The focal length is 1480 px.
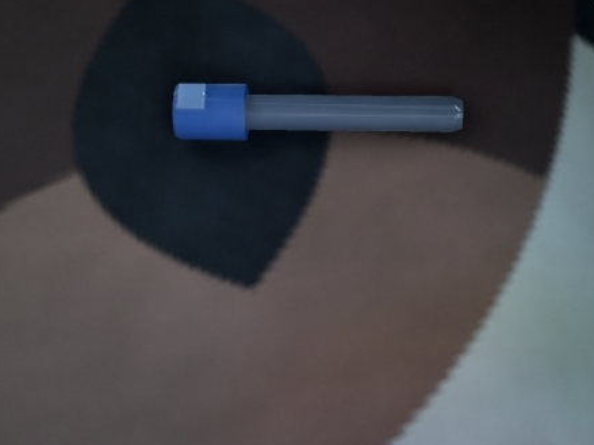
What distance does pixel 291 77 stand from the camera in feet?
2.133

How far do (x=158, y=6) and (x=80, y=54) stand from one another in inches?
1.66

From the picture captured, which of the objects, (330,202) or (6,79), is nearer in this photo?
(330,202)

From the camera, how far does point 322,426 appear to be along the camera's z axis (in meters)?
0.581

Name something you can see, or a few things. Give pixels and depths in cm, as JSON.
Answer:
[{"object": "marker", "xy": [236, 107], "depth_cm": 62.0}]

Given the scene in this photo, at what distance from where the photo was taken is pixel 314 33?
0.658 meters

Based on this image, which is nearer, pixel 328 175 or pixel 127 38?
pixel 328 175

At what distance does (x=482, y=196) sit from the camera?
0.616 m

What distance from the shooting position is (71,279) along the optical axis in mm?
620

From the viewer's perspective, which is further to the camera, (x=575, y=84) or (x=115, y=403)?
(x=575, y=84)

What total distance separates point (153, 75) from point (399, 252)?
141 mm

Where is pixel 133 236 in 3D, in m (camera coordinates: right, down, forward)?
(-0.069, 0.006, 0.626)

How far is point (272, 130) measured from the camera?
2.099ft

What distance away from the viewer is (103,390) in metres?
0.598

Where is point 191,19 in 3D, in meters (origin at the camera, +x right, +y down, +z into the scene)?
(-0.048, -0.092, 0.669)

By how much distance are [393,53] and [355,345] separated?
13.7cm

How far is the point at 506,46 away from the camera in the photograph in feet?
2.115

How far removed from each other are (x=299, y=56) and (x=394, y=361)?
150 millimetres
